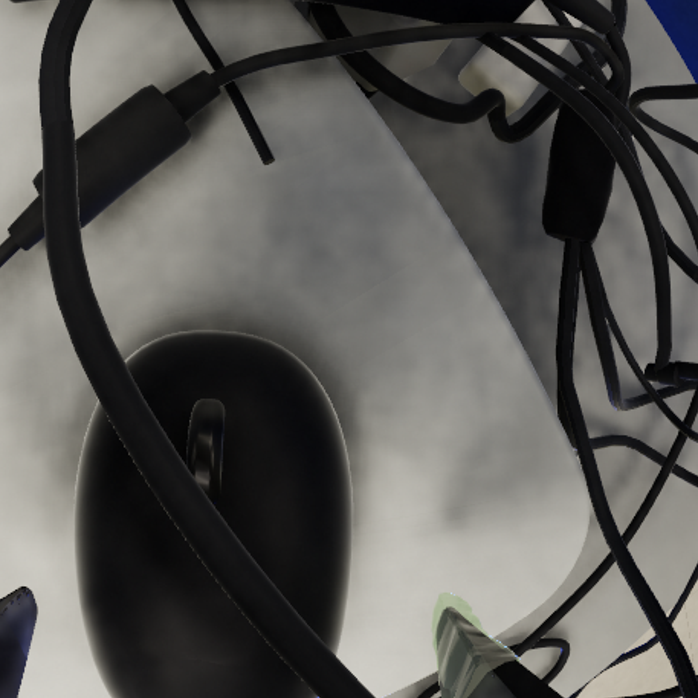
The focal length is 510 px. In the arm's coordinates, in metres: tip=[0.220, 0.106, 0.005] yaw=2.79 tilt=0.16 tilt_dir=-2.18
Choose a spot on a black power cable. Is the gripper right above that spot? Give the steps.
Black power cable: at (148, 118)
Where the gripper would land: (234, 572)
Error right in the picture ≈ -0.020 m
Error up in the picture ≈ 0.103 m
Picture right, in the arm's axes = (cos(yaw), sin(yaw)) = (cos(2.79), sin(2.79)) = (-0.939, 0.344)
Picture up, in the arm's axes = (-sin(yaw), cos(yaw)) = (-0.344, -0.939)
Move = error right * picture right + error up * picture up = -0.020 * (-0.939, 0.344) + 0.103 * (-0.344, -0.939) = (-0.017, -0.104) m
Target = tip + move = (0.220, 0.106) + (-0.017, -0.104) = (0.203, 0.002) m
Distance to move = sqrt((-0.017)^2 + (-0.104)^2) = 0.105 m
Lined up (within 0.02 m)? 0.105 >= 0.02, so no
